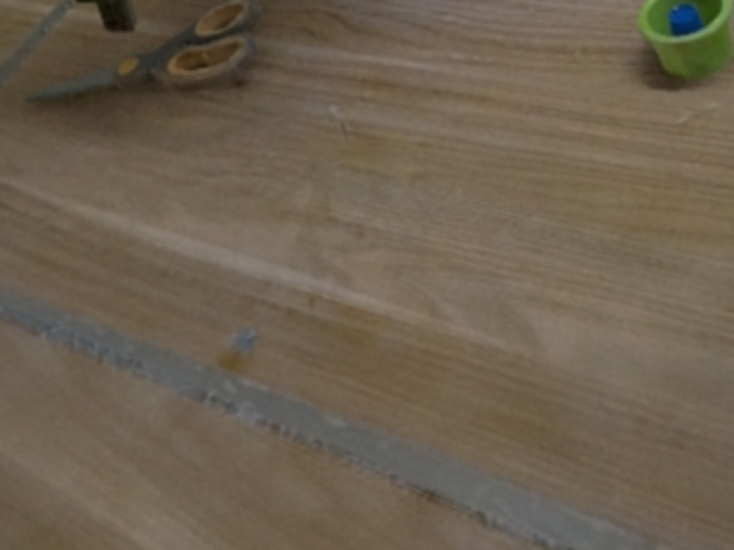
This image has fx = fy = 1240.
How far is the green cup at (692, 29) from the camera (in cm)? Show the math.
Actual span ≈ 4.3 cm
Opposite edges: (651, 43), (729, 17)
Span in pixels = √((729 − 651)² + (43 − 17)²) = 82 px
Distance from the camera = focal length × actual span ÷ span in pixels = 1240 × 4.3 ÷ 82 = 65.0 cm
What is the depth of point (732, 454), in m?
0.541
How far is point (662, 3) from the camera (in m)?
0.713
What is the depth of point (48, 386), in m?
0.763
